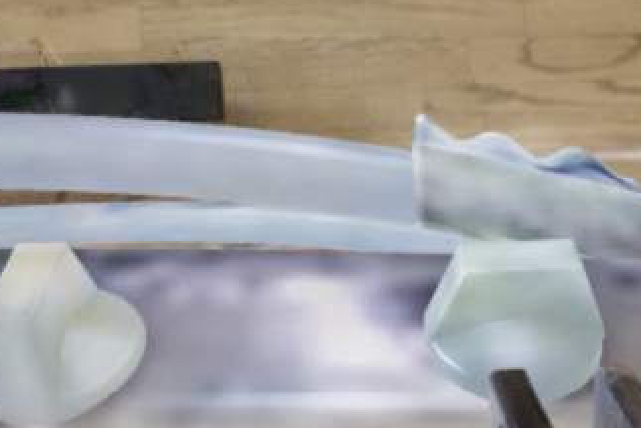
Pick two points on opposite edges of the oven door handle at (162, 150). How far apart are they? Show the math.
Actual size ≈ 2.6 cm
Edge pixels: (160, 194), (165, 120)
Size in pixels = √((165 - 160)² + (194 - 120)²) = 74 px
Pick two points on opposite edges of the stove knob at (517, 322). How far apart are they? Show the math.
Actual size ≈ 4.7 cm
Edge pixels: (424, 326), (599, 319)
Size in pixels = √((599 - 424)² + (326 - 319)²) = 175 px
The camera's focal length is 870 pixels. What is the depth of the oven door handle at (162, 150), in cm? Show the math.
Depth = focal length × actual size / size in pixels = 870 × 2.6 / 74 = 30.6 cm
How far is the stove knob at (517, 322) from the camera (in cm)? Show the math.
Depth = focal length × actual size / size in pixels = 870 × 4.7 / 175 = 23.4 cm
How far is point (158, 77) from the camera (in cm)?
104.0
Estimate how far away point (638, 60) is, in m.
1.151
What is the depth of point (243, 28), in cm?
113.2
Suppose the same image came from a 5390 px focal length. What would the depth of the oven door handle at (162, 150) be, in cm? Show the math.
Depth = focal length × actual size / size in pixels = 5390 × 2.6 / 74 = 189.4 cm
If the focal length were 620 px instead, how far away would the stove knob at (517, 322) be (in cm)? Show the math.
Depth = focal length × actual size / size in pixels = 620 × 4.7 / 175 = 16.7 cm
